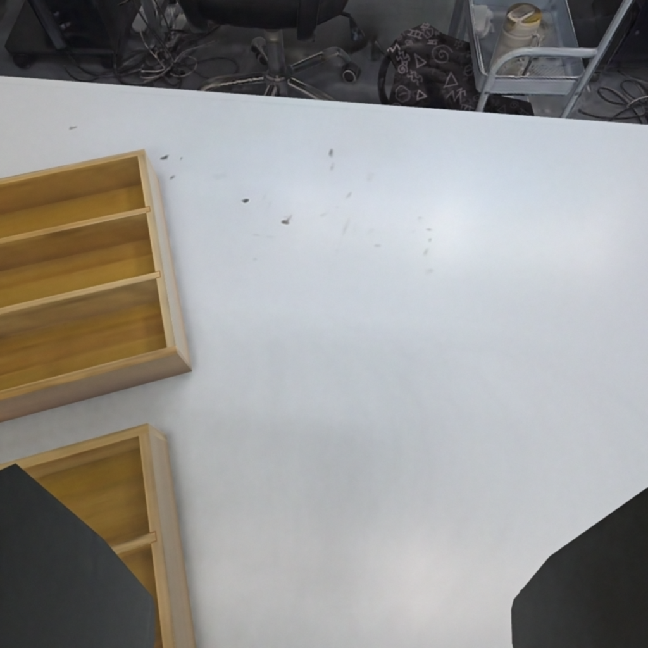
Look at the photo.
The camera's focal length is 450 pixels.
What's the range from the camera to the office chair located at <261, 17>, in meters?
1.12 m

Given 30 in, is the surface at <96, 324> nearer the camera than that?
Yes

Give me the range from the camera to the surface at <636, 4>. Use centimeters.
144 cm

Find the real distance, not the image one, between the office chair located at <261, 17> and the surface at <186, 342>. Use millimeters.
1078 mm

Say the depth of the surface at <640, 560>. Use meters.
0.05 m

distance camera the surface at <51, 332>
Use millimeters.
372 mm

